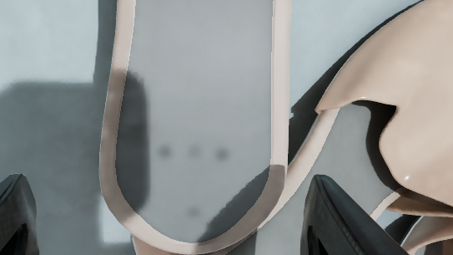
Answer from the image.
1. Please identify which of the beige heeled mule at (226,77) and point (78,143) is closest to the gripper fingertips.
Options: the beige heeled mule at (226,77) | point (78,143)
the beige heeled mule at (226,77)
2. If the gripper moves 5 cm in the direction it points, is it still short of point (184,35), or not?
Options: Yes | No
No
